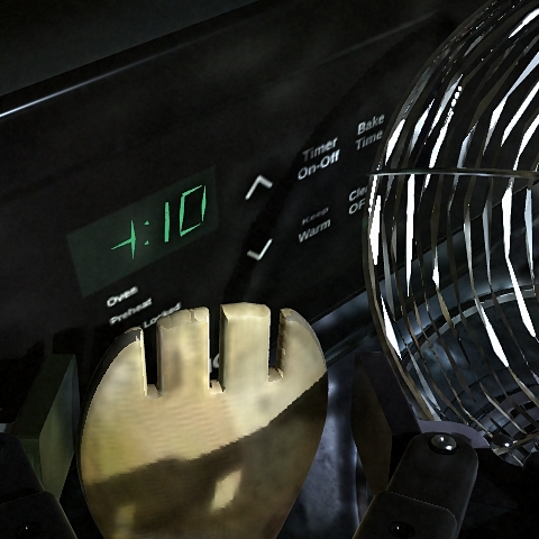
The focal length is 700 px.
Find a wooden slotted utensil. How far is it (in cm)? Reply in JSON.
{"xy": [131, 457], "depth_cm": 15.9}
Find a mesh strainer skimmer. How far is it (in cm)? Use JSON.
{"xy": [411, 91], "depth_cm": 19.0}
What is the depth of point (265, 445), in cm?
16.7
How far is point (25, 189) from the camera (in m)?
0.165
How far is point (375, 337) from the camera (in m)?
0.454
